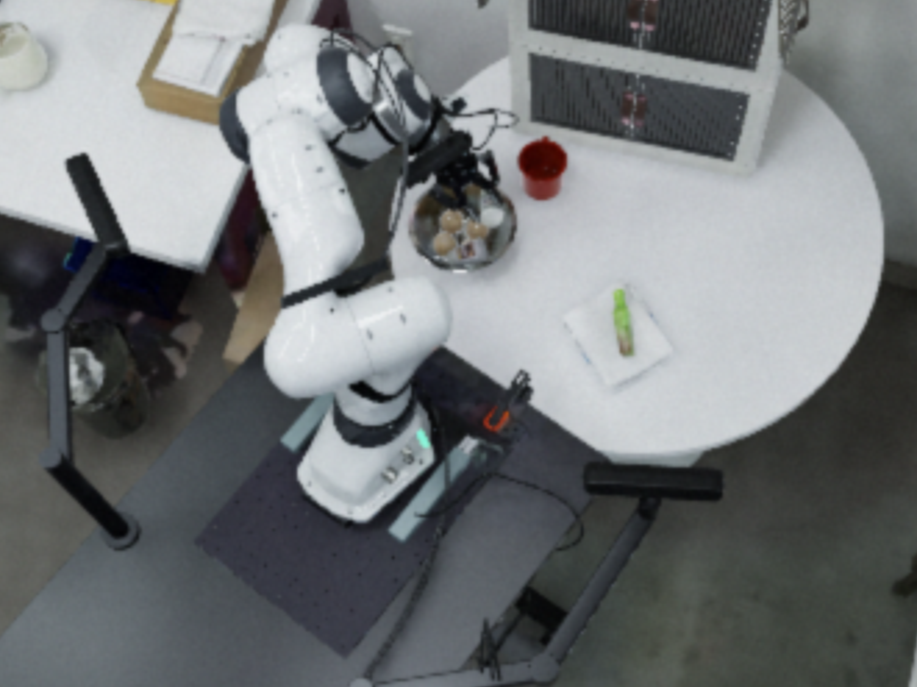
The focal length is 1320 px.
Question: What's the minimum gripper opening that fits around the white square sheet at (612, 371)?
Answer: approximately 14 centimeters

